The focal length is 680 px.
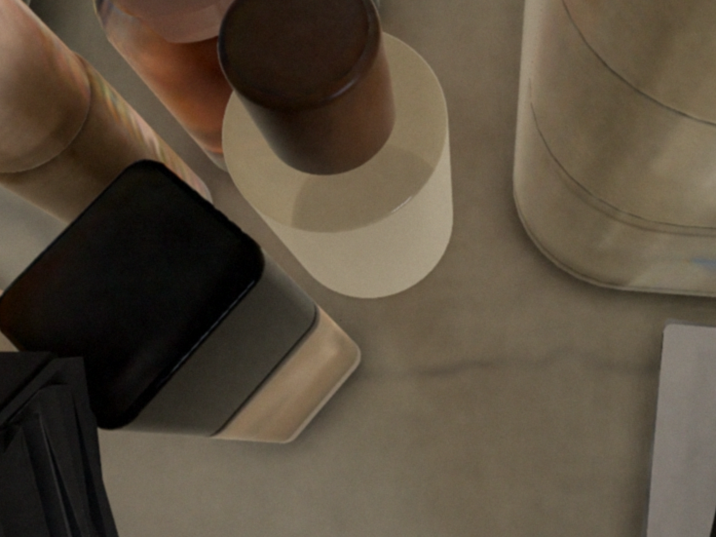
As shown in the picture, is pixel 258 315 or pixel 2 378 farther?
pixel 258 315

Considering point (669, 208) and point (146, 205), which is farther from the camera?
point (669, 208)

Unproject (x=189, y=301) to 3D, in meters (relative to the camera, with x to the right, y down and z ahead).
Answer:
(-0.026, 0.005, 0.110)

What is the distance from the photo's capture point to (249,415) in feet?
0.506

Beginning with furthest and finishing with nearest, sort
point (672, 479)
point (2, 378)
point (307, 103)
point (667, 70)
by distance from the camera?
point (672, 479) > point (307, 103) > point (667, 70) > point (2, 378)

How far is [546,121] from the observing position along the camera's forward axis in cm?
14.9

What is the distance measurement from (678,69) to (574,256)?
99 mm

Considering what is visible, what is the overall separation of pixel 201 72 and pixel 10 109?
0.046m

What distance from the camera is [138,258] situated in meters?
0.113

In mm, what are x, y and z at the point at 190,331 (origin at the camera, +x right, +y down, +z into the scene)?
(-26, 10, 108)

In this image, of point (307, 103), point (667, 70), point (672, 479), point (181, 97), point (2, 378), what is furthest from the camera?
point (181, 97)

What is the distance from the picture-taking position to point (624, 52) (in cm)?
10.4

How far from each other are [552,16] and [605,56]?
19 mm

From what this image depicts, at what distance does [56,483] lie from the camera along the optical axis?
0.071 meters

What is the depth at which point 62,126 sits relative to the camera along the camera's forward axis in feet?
0.499

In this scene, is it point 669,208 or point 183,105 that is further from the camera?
point 183,105

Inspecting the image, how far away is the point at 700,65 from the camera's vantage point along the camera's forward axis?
9.4 centimetres

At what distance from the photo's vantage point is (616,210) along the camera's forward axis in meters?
0.150

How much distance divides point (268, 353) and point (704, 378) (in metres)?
0.097

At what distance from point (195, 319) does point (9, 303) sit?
0.103 ft

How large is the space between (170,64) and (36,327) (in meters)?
0.078

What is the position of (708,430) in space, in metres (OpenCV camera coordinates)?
(0.079, 0.037, 0.148)

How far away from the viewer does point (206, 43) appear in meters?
0.161
